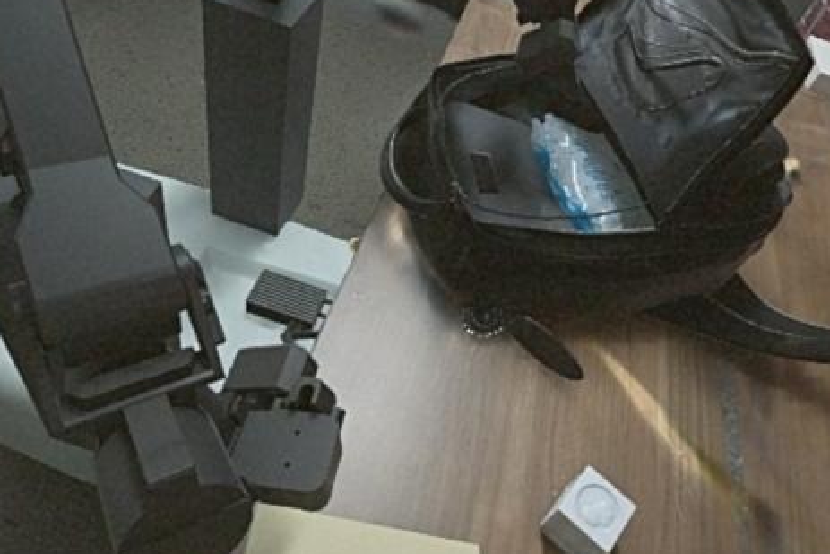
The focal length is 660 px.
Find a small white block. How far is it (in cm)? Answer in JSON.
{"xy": [590, 497], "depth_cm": 57.9}
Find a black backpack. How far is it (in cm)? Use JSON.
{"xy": [716, 104], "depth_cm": 67.9}
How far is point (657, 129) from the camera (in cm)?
73.6
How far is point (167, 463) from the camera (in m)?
0.282
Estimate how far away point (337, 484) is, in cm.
58.1
